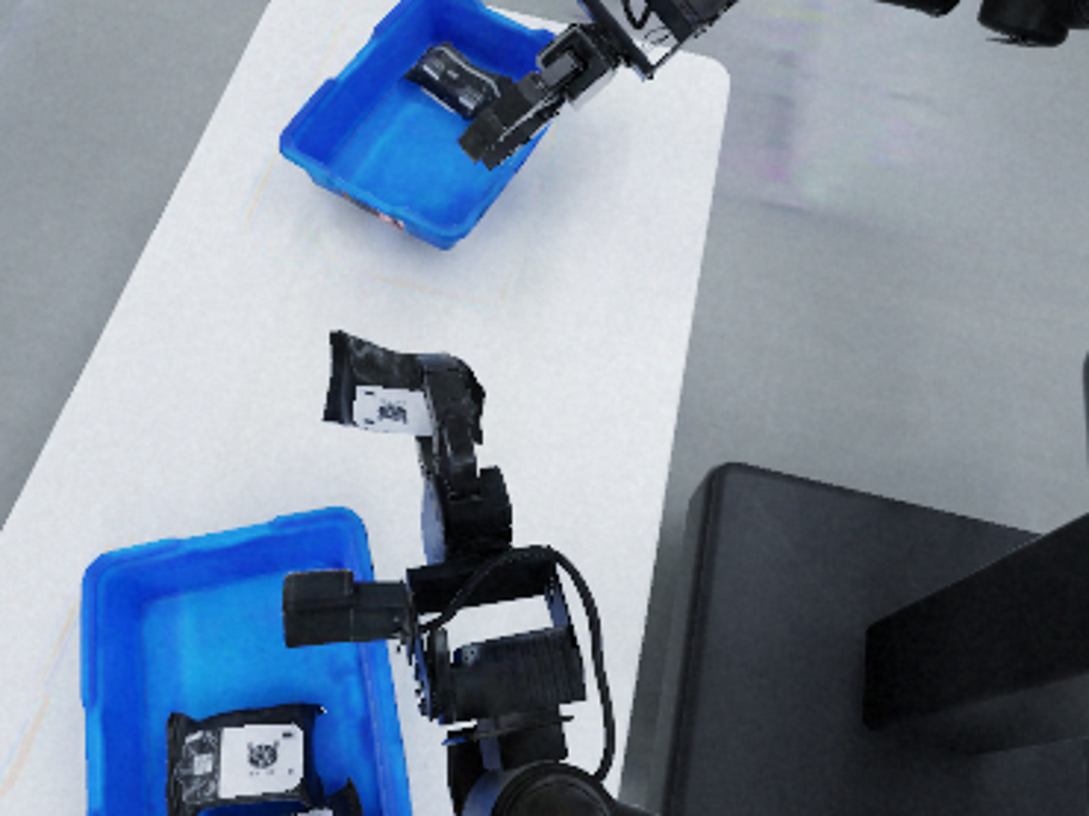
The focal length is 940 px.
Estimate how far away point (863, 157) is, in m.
2.158
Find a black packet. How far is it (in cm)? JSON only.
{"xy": [372, 393], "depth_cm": 71.1}
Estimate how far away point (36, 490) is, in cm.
89.3
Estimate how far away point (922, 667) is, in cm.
116.5
